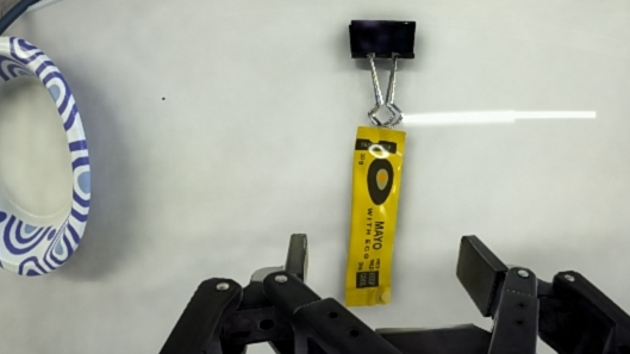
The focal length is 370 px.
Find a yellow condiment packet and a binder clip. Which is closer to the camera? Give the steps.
Yellow condiment packet: at (378, 157), depth ≈ 19.6 cm
Binder clip: at (379, 38), depth ≈ 17.3 cm
Depths: 17.3 < 19.6
Answer: binder clip
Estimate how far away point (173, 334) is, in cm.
8.4
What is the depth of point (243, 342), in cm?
11.0
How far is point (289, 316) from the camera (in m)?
0.098
